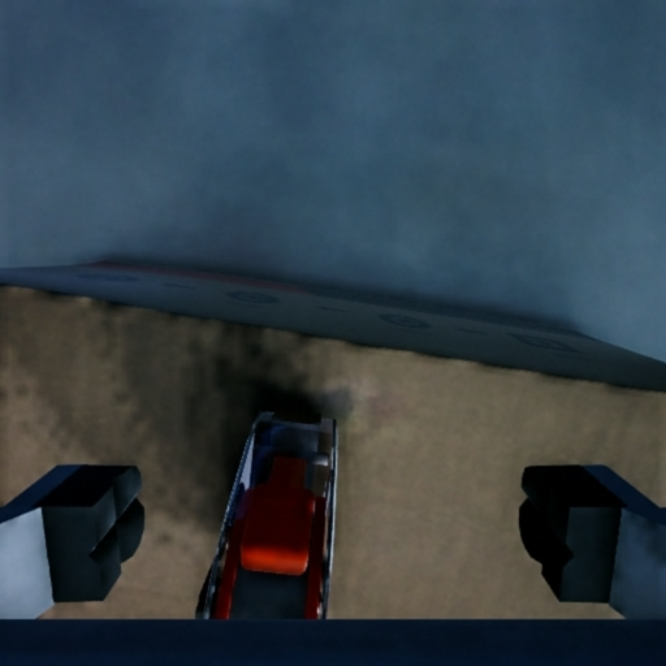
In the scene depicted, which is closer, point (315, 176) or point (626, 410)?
point (626, 410)

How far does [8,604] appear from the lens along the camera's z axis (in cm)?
6.8

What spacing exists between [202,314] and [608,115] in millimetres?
243

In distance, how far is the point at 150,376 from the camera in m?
0.14

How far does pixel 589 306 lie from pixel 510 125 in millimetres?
112

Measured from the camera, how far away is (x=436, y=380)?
13.5cm

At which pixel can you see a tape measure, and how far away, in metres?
(266, 489), 0.104 metres

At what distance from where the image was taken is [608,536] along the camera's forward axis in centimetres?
7.2

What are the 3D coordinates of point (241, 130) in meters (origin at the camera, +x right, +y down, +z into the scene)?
(-0.050, -0.110, 0.241)

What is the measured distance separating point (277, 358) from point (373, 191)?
0.15m

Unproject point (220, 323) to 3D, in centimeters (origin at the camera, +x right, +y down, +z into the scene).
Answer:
(-3.4, -0.3, 13.2)

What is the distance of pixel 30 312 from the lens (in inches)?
5.18

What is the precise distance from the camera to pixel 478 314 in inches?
10.21

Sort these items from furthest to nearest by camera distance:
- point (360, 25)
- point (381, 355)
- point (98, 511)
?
point (360, 25)
point (381, 355)
point (98, 511)

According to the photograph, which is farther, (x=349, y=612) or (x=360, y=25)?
(x=360, y=25)

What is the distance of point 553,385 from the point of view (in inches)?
5.33

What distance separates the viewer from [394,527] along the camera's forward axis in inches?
5.71

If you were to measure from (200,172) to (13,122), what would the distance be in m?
0.10
